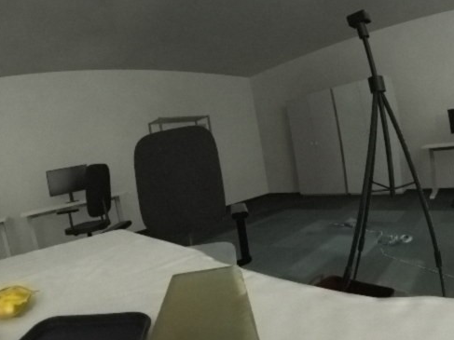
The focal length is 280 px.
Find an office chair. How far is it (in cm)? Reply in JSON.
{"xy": [182, 195], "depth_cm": 143.8}
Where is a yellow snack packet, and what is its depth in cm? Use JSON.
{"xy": [8, 299], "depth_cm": 29.5}
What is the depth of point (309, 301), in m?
0.28
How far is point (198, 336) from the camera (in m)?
0.08
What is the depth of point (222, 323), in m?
0.09
